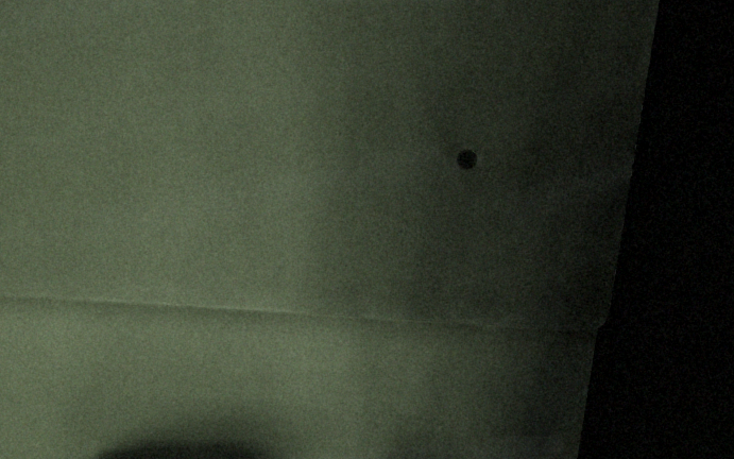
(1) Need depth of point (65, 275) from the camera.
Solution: 12.7 centimeters
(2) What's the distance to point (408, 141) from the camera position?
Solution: 11.9 centimeters
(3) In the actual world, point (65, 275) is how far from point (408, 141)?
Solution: 5.2 centimeters
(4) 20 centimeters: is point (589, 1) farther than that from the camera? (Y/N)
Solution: N
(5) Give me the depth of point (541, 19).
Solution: 11.4 centimeters
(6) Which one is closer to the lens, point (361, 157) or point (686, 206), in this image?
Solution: Point (361, 157)
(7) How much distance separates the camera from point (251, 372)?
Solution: 14.7 centimeters
